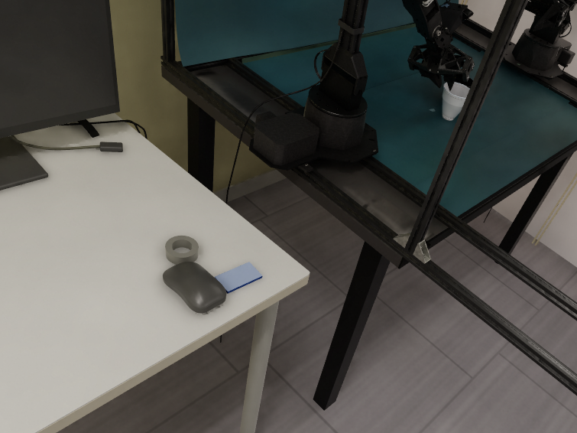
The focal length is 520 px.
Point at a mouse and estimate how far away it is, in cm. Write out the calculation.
Pixel: (183, 275)
Edge pixels: (182, 299), (208, 272)
Span in the image = sqrt((208 - 182)^2 + (299 - 272)^2) = 37 px
Real span ≈ 5.8 cm
Depth = focal length * real span / span in the image = 520 * 5.8 / 37 = 81.5 cm
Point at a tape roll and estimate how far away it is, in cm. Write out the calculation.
Pixel: (172, 254)
Edge pixels: (165, 250), (198, 250)
Span in the image = 198 - 165 = 33 px
Real span ≈ 5.2 cm
Depth = focal length * real span / span in the image = 520 * 5.2 / 33 = 81.9 cm
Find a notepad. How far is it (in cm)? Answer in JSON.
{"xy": [235, 282], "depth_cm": 84.0}
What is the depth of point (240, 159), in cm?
196.3
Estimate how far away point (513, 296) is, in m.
2.073
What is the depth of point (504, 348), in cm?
187.2
